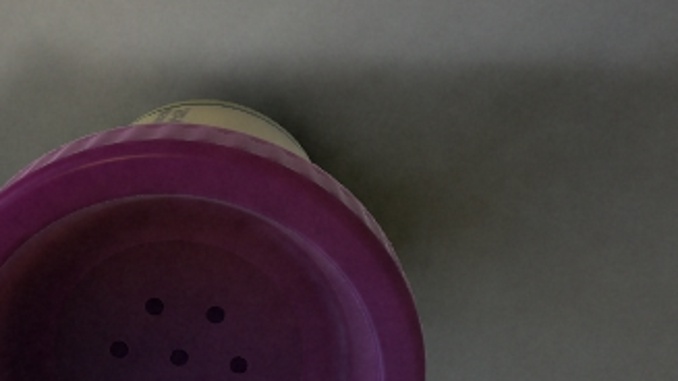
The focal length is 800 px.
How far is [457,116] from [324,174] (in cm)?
5.5

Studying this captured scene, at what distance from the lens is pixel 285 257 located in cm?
8.3

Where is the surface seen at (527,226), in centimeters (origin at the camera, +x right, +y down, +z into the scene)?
(3.1, 0.6, 13.7)

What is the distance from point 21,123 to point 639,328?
0.110 m

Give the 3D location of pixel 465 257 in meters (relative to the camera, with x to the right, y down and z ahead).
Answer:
(0.021, 0.011, 0.138)

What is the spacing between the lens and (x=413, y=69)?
0.127 m

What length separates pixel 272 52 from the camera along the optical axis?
0.124 metres

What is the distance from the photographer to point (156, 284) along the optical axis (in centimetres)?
8.2

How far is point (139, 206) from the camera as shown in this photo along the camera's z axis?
7.9 centimetres

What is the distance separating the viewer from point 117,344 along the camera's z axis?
0.084 meters

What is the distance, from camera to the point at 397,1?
0.124m

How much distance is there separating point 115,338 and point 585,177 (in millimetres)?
84

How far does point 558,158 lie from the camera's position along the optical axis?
13.4cm

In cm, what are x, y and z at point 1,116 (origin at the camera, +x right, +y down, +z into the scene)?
(-5.3, -1.2, 12.3)

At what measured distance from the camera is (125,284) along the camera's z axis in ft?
0.269
